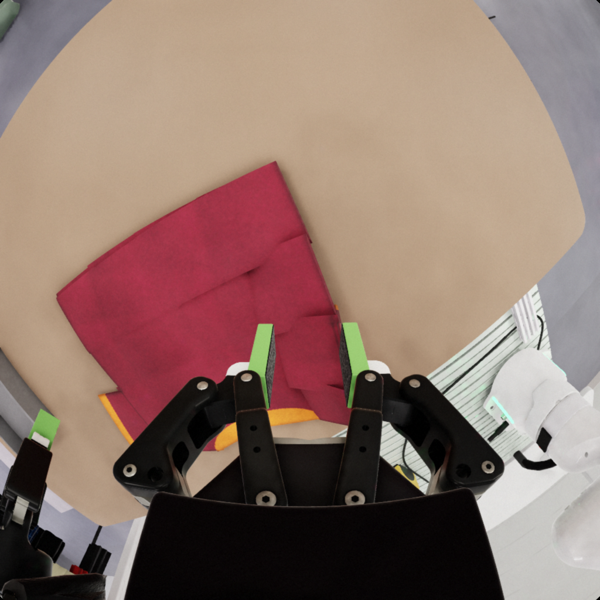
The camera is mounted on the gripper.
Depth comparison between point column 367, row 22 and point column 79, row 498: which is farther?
point column 79, row 498
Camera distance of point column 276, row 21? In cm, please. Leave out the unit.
18.7
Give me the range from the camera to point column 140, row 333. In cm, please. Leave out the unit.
27.6
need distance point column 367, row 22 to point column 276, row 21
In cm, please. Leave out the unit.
9.0
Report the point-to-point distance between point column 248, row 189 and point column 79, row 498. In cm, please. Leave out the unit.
73.9
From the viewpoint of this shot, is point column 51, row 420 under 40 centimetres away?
Yes.
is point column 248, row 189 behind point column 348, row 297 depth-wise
No.
